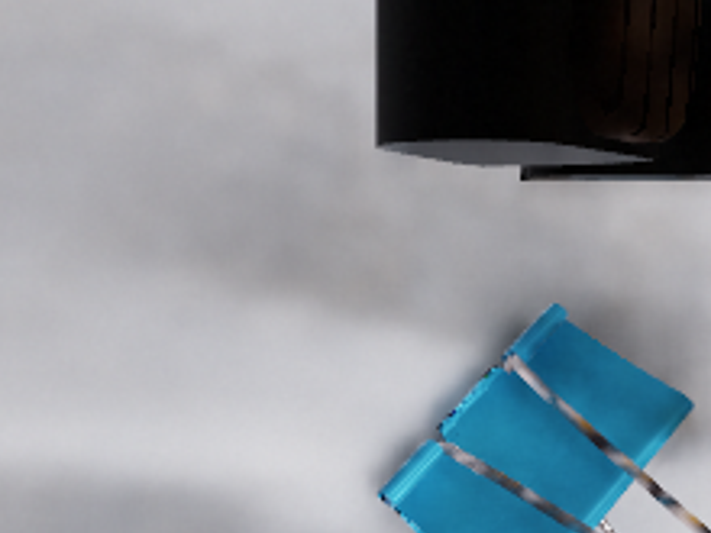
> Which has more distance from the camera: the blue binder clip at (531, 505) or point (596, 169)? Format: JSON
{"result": "blue binder clip at (531, 505)"}
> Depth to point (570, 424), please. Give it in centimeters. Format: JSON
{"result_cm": 11.7}
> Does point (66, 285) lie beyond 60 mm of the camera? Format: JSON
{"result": true}
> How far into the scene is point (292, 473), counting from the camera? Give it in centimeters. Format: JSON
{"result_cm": 11.4}
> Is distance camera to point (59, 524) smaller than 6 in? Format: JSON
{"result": true}
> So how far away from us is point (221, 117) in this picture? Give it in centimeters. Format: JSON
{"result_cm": 11.3}
